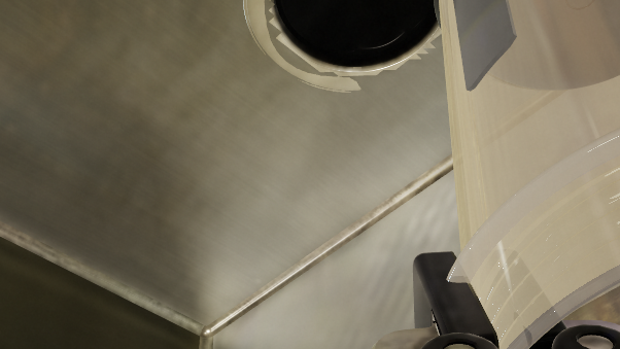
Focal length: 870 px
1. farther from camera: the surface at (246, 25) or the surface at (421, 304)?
The surface at (246, 25)
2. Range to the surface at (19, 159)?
19.8 inches
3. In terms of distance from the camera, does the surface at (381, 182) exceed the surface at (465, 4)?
Yes
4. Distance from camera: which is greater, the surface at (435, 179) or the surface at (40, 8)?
The surface at (435, 179)
